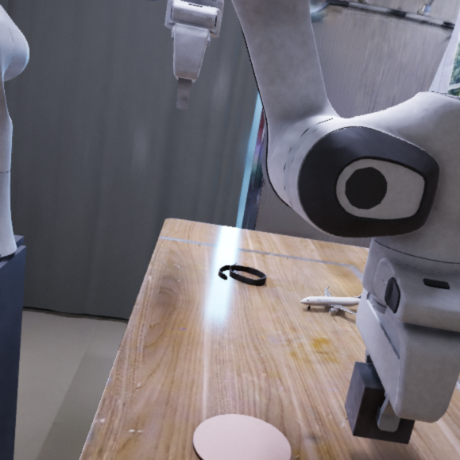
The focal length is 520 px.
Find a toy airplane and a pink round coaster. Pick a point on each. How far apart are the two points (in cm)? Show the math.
Toy airplane: at (334, 300), depth ≈ 92.3 cm
Pink round coaster: at (233, 453), depth ≈ 49.5 cm
Gap in the image plane ≈ 19.5 cm
Depth gap = 92.3 - 49.5 = 42.8 cm
Distance = √(gap in the image plane² + depth gap²) = √(19.5² + 42.8²) = 47.0 cm
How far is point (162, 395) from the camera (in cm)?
57.6
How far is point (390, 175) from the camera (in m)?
0.391
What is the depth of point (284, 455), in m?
0.505
